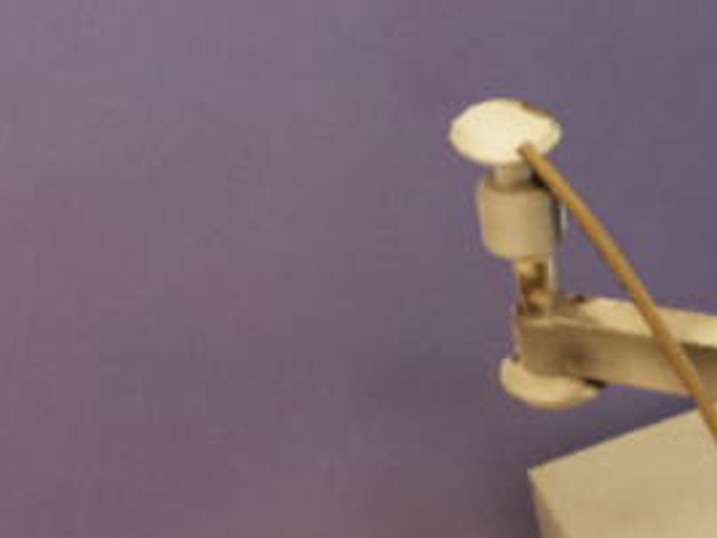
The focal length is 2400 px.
(1) Please tell me the depth of point (309, 54) as seen from the camera.
Solution: I'd say 5.2 feet.
(2) How far away does point (111, 357) sit from the point where this was shot?
Solution: Maybe 5.4 feet.
(3) Camera distance of point (185, 451)?
Solution: Depth: 5.6 feet.
(4) 4 feet: is point (432, 370) farther than that from the camera?
Solution: yes
(5) Who's closer to the camera, point (373, 279) or point (512, 196)?
Solution: Point (512, 196), I think.
(6) Estimate the distance between the camera and point (448, 381).
Solution: It's 5.7 feet away.
(7) Between point (185, 451) and point (373, 279), what's the distance?
Solution: I'd say 0.6 feet.
